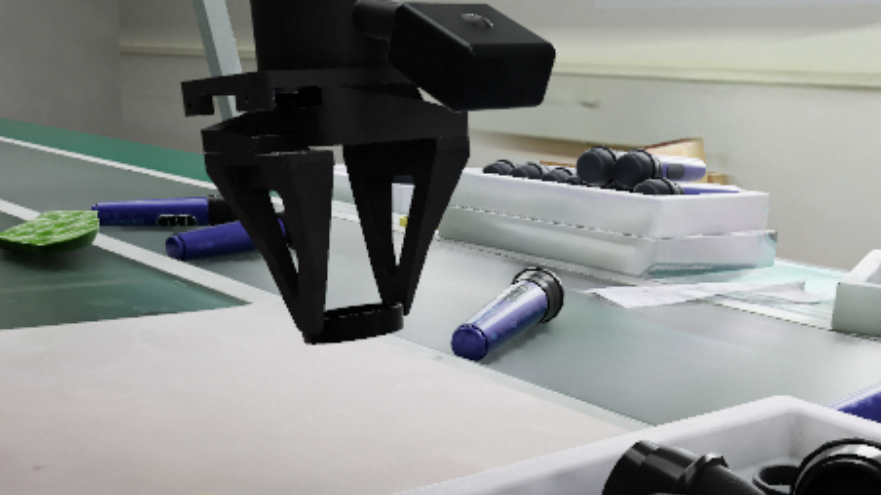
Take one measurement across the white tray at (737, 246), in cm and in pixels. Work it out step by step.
Physical size ≈ 43.9 cm
Edges: (438, 232), (773, 259)
Size in the image = √((773 - 438)² + (259 - 232)²) = 336 px
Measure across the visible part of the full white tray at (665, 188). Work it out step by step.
Physical size ≈ 36.8 cm
Edges: (485, 166), (767, 213)
Size in the image = √((767 - 485)² + (213 - 166)²) = 286 px
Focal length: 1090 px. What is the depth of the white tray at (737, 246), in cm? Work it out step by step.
Distance from the camera = focal length · physical size / size in the image = 1090 · 43.9 / 336 = 142.4 cm
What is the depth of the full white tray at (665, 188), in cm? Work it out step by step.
Distance from the camera = focal length · physical size / size in the image = 1090 · 36.8 / 286 = 140.3 cm
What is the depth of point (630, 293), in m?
1.14
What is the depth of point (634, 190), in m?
1.31
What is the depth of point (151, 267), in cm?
110.7
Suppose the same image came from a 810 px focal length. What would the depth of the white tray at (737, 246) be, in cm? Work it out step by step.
Distance from the camera = focal length · physical size / size in the image = 810 · 43.9 / 336 = 105.8 cm
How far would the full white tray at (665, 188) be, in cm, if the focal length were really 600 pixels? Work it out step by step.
Distance from the camera = focal length · physical size / size in the image = 600 · 36.8 / 286 = 77.2 cm
